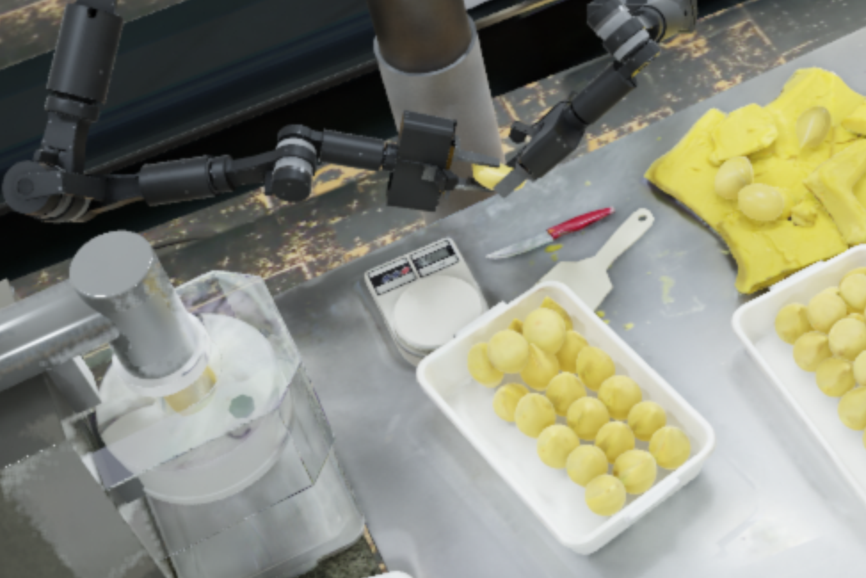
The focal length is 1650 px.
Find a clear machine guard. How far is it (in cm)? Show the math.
Location: (171, 481)
Opposite edges: (94, 461), (301, 357)
Span in pixels = √((301 - 94)² + (461 - 357)²) = 232 px
True span ≈ 28.9 cm
Depth = focal length · true span / span in pixels = 1650 · 28.9 / 232 = 205.5 cm
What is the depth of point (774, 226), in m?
2.566
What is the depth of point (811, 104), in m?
2.734
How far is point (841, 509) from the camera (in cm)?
230.9
